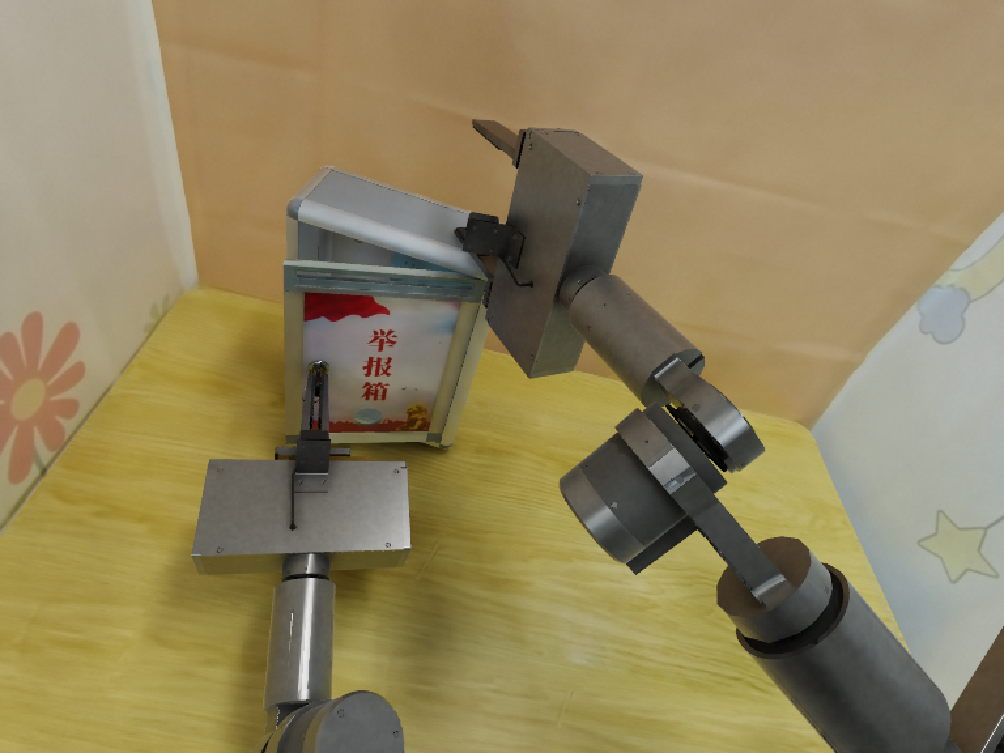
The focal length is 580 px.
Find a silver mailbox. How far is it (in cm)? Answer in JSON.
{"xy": [339, 317], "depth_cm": 55.0}
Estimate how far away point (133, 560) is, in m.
0.55
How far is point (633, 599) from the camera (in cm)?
65.7
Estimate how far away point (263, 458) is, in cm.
66.4
